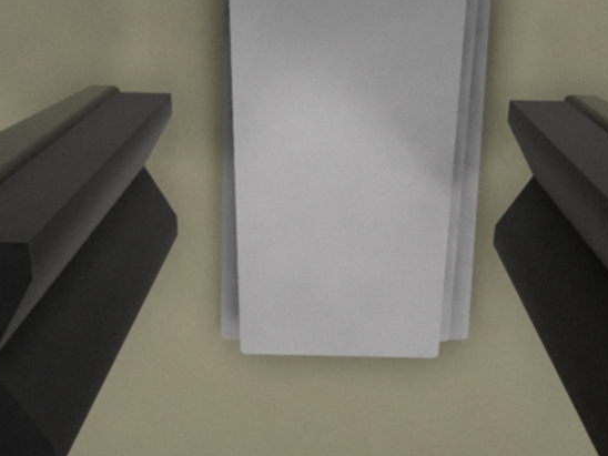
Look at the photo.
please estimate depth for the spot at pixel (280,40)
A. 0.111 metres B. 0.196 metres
A
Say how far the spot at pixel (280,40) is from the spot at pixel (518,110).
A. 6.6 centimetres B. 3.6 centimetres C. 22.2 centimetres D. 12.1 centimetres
B
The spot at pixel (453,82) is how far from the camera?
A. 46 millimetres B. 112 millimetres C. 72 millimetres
B
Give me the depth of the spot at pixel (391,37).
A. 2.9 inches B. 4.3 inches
B
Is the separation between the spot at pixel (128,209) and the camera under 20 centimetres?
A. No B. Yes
B
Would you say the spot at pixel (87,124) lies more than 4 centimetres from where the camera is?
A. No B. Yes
B
